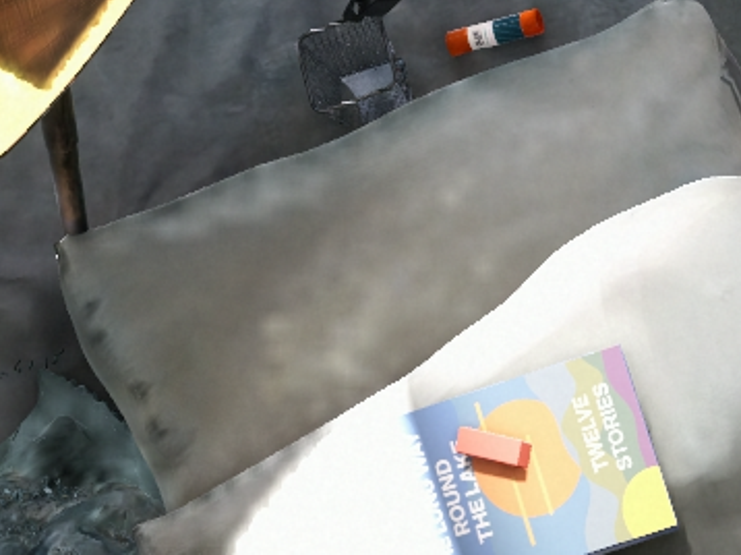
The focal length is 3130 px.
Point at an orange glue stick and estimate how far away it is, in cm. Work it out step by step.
Location: (516, 30)
Edges: (468, 40), (542, 20)
Size in the image = √((542 − 468)² + (40 − 20)²) = 77 px
Real size ≈ 8.2 cm
Distance = focal length × real size ÷ size in the image = 3130 × 8.2 ÷ 77 = 333.3 cm
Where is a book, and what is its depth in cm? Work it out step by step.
Location: (501, 508)
Edges: (403, 515), (649, 436)
Size in the image = √((649 − 403)² + (515 − 436)²) = 258 px
Real size ≈ 23.8 cm
Distance = focal length × real size ÷ size in the image = 3130 × 23.8 ÷ 258 = 288.7 cm
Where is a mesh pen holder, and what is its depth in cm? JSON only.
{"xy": [375, 98], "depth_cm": 337.4}
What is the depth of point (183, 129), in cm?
334.1
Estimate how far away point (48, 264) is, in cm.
326.7
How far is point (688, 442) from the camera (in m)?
2.890
